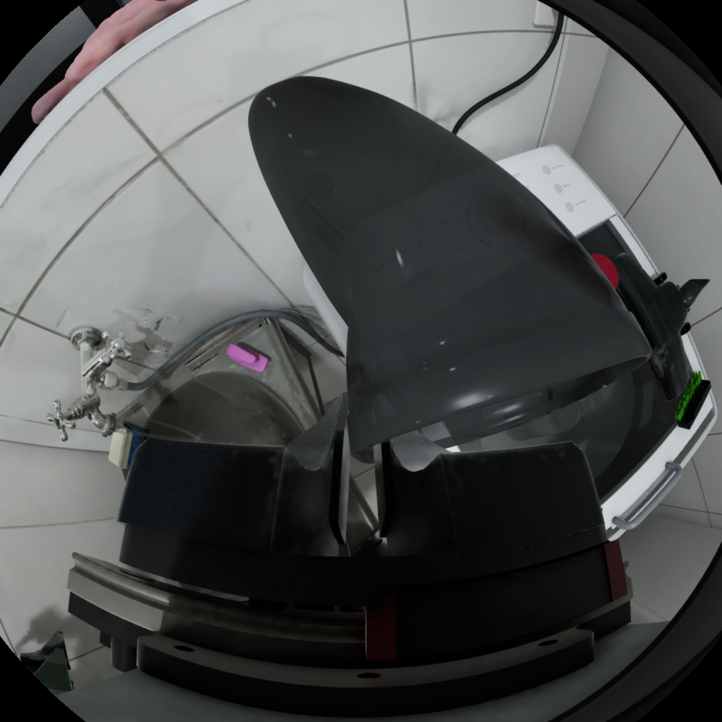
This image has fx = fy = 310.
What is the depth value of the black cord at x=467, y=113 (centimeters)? 33.4
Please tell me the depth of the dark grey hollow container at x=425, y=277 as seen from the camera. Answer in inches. 3.1
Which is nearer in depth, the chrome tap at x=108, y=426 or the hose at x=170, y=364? chrome tap
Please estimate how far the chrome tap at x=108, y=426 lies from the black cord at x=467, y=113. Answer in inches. 26.9
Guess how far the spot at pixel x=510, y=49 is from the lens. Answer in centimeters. 25.3
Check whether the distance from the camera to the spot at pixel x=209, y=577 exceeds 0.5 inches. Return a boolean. true
